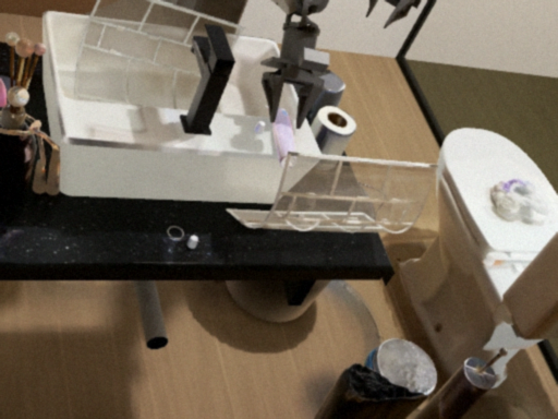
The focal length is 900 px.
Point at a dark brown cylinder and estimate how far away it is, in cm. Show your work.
Location: (473, 384)
Edges: (452, 376), (478, 400)
Apparent span = √((478 - 452)² + (400 - 376)²) = 35 px
Real span ≈ 8.3 cm
Distance from the camera = focal length × real span / apparent span = 900 × 8.3 / 35 = 213.4 cm
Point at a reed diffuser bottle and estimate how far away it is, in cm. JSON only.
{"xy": [14, 184], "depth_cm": 134.6}
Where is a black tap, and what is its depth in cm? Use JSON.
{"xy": [215, 88], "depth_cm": 136.3}
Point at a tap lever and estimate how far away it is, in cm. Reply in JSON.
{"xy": [219, 63], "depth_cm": 133.0}
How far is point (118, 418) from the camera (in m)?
2.099
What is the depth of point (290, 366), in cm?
237.4
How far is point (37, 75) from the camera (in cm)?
158.6
